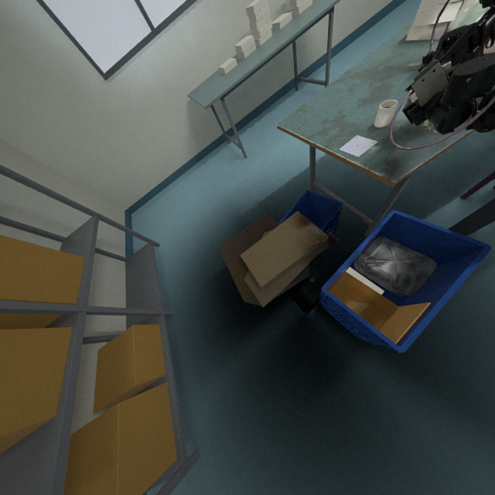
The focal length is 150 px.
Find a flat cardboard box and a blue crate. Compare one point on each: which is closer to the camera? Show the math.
Flat cardboard box: at (288, 249), depth: about 88.9 cm
Blue crate: at (435, 244), depth: about 63.6 cm
Compare the depths: 63.6 < 88.9
Answer: blue crate
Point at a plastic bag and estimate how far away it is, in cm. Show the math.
Position in the image: (395, 266)
Opposite edges: (382, 286), (406, 247)
Size in pixels = sqrt((406 - 382)^2 + (286 - 247)^2) = 46 px
True size: about 22.2 cm
Depth = focal length * true size / size in pixels = 150 * 22.2 / 46 = 72.4 cm
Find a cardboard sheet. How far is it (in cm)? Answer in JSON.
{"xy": [266, 291], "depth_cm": 87.2}
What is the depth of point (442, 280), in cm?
57.8
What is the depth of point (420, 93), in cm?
42.1
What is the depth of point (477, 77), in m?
0.318
